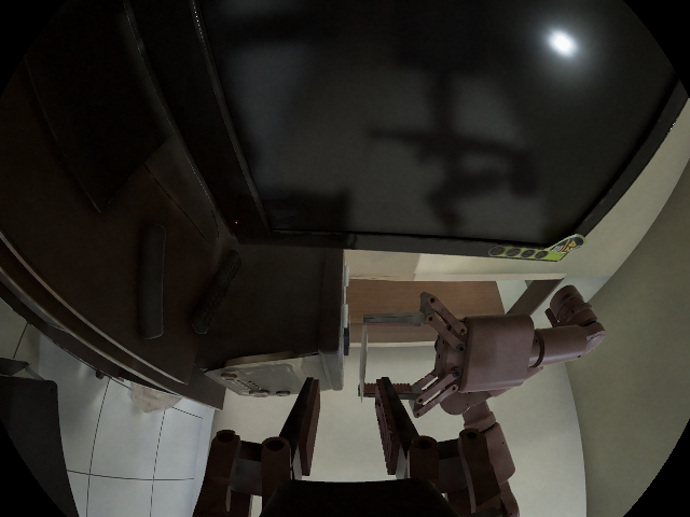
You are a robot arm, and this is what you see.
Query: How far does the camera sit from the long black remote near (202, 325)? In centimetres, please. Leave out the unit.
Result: 35.4
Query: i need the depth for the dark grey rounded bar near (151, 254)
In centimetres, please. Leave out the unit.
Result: 24.7
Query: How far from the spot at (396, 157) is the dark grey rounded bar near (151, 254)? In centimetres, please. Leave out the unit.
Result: 30.5
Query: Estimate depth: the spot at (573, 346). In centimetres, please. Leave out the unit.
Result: 22.3
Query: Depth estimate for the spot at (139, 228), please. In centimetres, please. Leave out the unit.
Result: 24.1
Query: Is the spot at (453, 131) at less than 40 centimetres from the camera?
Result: yes
